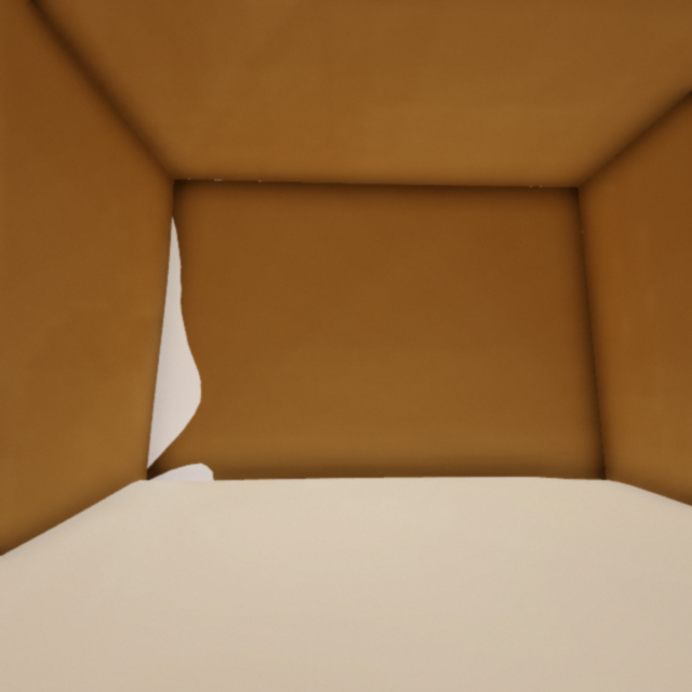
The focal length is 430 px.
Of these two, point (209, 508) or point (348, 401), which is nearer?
point (209, 508)

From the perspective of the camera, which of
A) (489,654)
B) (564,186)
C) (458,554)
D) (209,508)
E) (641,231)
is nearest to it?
(489,654)

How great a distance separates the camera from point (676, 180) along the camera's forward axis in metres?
0.115

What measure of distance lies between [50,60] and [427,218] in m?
0.115

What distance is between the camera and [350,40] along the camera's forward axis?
94 millimetres

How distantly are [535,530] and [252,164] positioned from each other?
0.135 meters

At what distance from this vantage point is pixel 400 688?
44mm

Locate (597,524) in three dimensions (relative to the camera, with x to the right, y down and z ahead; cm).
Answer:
(5.3, 3.8, 9.2)

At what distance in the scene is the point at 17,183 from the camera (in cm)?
8.1

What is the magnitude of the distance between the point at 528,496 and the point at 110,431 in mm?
111

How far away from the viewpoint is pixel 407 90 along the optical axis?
11.0 cm

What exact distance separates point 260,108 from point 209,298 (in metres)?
0.064

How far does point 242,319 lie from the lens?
0.151 m

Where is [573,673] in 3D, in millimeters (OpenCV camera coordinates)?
(24, 35, 46)

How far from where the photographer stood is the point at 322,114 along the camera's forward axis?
0.391ft

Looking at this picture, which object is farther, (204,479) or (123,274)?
(204,479)

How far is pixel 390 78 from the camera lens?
0.347ft

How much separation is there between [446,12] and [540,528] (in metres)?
0.107

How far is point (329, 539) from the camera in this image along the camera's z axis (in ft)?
0.274

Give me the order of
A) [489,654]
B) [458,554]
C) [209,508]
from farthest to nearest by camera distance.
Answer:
[209,508], [458,554], [489,654]

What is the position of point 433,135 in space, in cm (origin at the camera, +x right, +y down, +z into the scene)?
(2.6, -6.3, 12.9)

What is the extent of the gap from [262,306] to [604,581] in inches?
4.75
